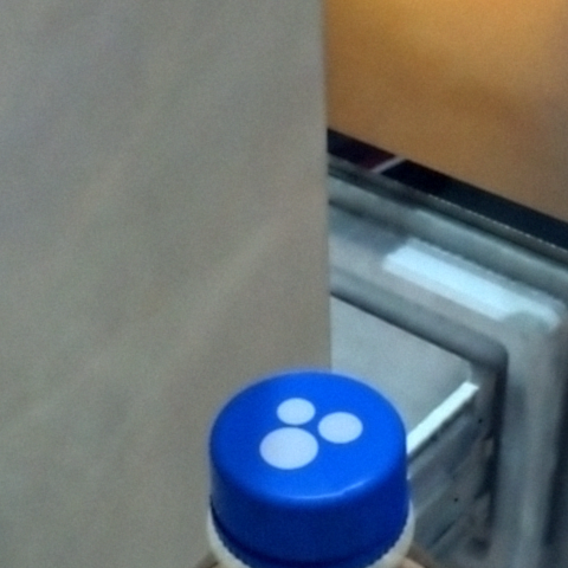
[request] the depth at the point at (x=7, y=400) in cm? Just the number.
[reply] 26.5
[request] How far from the camera would you say the point at (x=547, y=318) is in cm? Just the number.
[reply] 66.6
[request] how far behind the point at (x=2, y=15), depth-wise, is the point at (x=489, y=47) in cm? Just the number.
[reply] 226.0
[request] What's farther from the viewpoint: the point at (x=553, y=141) or the point at (x=565, y=555)?
[reply] point at (x=553, y=141)
[request] What depth would a depth sensor at the camera report for the point at (x=440, y=346) in cm? Just the number.
[reply] 72.3
